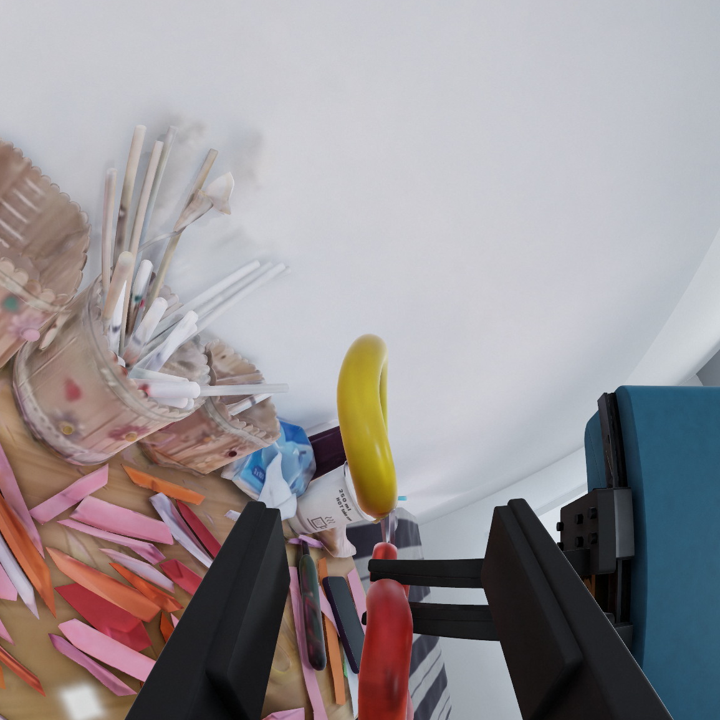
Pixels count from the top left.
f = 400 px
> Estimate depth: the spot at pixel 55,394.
~19.1 centimetres
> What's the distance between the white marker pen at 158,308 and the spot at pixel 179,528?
~20.2 centimetres
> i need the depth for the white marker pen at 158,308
~20.7 centimetres
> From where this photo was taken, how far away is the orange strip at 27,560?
~14.9 centimetres
